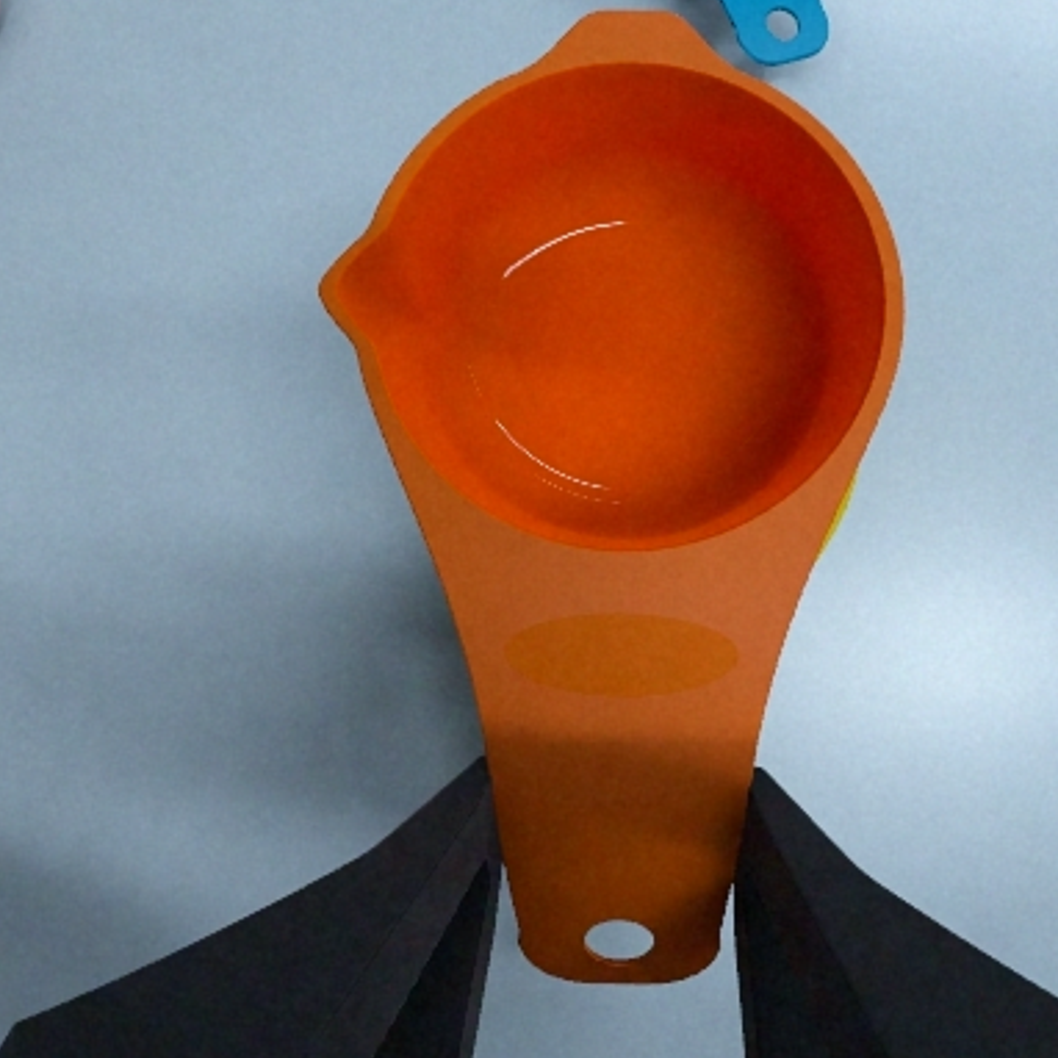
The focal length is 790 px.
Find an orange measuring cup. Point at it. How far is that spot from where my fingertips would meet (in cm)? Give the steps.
Where the fingertips would meet: pixel (620, 796), depth ≈ 10.1 cm
Orange measuring cup: pixel (574, 422), depth ≈ 13.1 cm
Ahead = object depth - fingertip depth = 13.1 - 10.1 = 3.0 cm
Right of the fingertips ≈ -0.8 cm
Down from the fingertips ≈ -5.2 cm
Distance = √(ahead² + right² + down²) = √(3.0² + (-0.8)² + (-5.2)²) = 6.1 cm
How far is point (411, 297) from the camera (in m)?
0.113
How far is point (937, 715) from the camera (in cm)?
19.7
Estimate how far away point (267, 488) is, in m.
0.211
